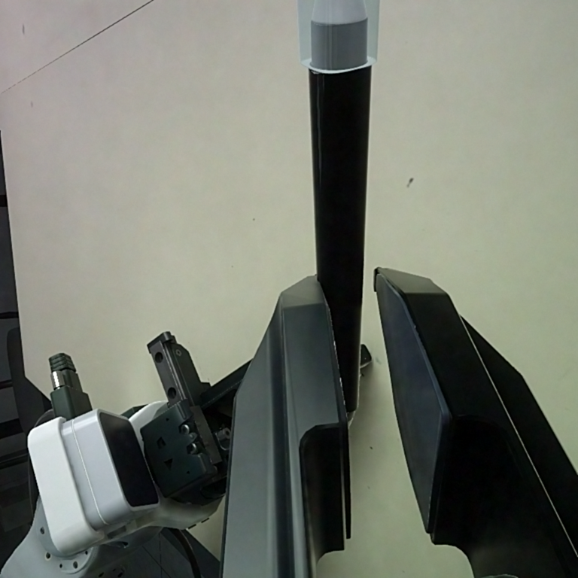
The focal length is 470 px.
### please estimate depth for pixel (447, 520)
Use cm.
6.6 centimeters.

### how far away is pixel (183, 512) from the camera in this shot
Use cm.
23.1 centimeters.

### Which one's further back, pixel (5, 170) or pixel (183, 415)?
Pixel (5, 170).

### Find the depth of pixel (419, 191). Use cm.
19.3 centimeters.

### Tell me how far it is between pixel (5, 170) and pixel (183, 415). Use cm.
59.5 centimeters.

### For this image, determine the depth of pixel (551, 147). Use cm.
15.6 centimeters.

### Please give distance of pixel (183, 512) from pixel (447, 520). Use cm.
19.7 centimeters.

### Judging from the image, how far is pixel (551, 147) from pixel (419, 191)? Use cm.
5.0 centimeters.

